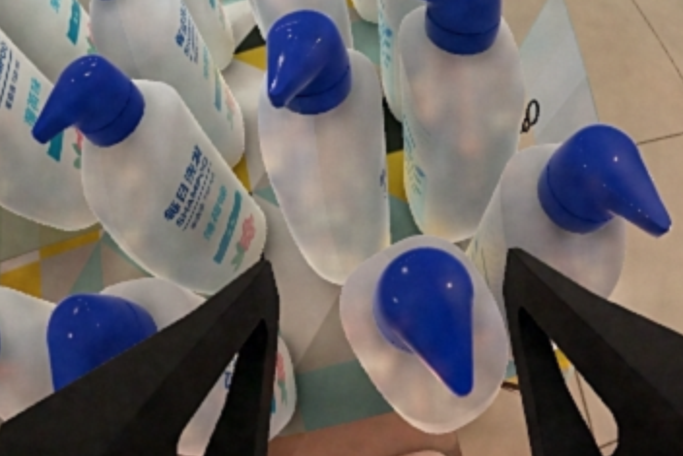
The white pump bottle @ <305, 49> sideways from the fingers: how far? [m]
0.030 m left.
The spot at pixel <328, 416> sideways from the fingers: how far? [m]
0.039 m left.
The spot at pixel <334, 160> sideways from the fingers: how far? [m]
0.022 m left.
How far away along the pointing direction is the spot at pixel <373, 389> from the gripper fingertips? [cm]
Around 13.7 cm.
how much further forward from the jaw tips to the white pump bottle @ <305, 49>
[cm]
Around 9.2 cm.
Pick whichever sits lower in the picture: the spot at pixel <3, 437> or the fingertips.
The spot at pixel <3, 437>.
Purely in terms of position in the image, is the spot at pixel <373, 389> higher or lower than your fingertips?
Lower.
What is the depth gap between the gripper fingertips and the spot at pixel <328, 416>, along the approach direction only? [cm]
Around 12.0 cm.
